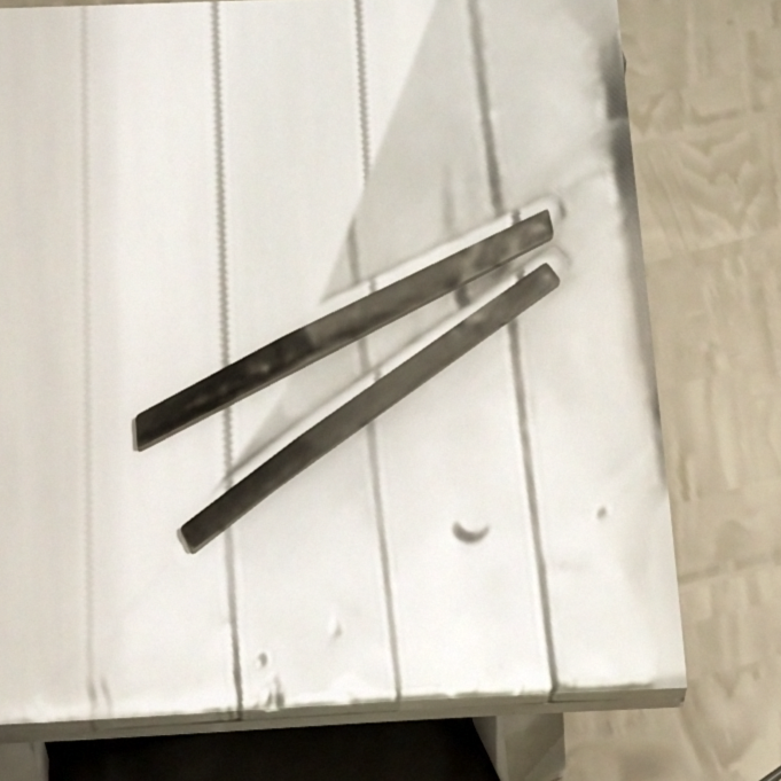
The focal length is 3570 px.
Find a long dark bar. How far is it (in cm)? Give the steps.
Position in the image: (357, 418)
Edge pixels: (183, 541), (553, 269)
Apparent span = √((553 - 183)² + (541 - 269)²) = 459 px
True span ≈ 29.4 cm
Depth = focal length × true span / apparent span = 3570 × 29.4 / 459 = 228.7 cm
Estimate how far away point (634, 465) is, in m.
2.20
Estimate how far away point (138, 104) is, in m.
2.31
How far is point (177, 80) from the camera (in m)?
2.32
